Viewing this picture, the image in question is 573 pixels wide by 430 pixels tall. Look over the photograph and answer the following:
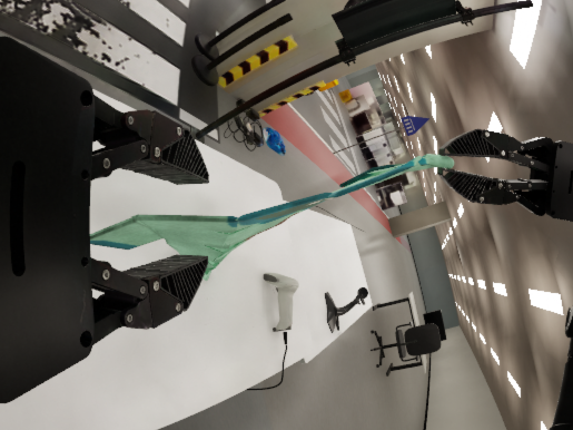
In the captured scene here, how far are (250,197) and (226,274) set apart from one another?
0.903ft

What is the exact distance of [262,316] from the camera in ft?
2.207

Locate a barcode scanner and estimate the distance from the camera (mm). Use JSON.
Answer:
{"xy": [285, 289], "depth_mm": 704}

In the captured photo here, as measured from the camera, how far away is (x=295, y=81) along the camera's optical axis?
1.542 m

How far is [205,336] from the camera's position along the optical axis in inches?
19.43

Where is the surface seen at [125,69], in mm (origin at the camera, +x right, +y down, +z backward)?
(-1018, -912, -1396)

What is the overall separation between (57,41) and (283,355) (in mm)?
1825

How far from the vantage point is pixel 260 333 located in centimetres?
64.4

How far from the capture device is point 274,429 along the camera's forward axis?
1503mm

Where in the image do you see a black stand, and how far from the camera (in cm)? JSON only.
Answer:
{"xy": [331, 305], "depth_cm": 115.4}

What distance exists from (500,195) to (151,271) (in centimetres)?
30.0

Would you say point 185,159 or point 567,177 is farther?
point 567,177

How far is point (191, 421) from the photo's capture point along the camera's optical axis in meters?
1.059

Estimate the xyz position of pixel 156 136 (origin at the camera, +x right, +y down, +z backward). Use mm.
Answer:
(-63, -38, -122)

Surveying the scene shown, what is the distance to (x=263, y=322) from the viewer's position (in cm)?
66.8

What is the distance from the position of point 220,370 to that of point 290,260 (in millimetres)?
474

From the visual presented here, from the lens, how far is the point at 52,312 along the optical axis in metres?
0.051

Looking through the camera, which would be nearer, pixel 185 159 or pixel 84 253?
pixel 84 253

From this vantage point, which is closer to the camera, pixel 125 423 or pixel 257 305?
pixel 125 423
